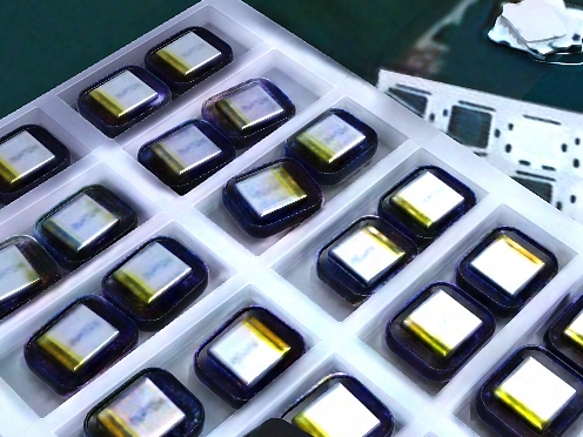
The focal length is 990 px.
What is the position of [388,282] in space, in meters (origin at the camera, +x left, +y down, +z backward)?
(-0.046, 0.031, -0.474)

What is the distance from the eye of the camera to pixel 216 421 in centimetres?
43.2

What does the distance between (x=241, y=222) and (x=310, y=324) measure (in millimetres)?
70

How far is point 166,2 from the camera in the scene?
2.072 feet

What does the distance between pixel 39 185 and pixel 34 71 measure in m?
0.11

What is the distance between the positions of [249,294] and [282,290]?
1.7 centimetres

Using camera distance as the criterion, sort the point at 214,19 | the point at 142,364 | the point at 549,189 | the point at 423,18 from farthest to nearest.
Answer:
the point at 423,18 > the point at 214,19 > the point at 549,189 > the point at 142,364

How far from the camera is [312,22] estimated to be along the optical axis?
0.63 metres

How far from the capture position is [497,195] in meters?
0.52

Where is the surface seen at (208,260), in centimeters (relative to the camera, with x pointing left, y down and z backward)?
(4.1, 2.1, -48.4)

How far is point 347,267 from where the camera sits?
477 millimetres

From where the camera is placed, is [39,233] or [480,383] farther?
[39,233]

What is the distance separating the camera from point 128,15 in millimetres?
621

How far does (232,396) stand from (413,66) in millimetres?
268

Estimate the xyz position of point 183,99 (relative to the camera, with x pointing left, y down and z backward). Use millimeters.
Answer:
(59, -66, -544)

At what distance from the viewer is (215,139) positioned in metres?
0.53

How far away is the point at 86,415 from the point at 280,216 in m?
0.14

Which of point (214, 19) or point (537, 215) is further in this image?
point (214, 19)

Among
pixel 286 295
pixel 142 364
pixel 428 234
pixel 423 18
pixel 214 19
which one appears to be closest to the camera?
pixel 142 364

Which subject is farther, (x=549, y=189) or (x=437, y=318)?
(x=549, y=189)

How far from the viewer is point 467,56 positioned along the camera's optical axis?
0.62 meters

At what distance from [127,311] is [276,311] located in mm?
70

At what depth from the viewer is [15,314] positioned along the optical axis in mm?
445
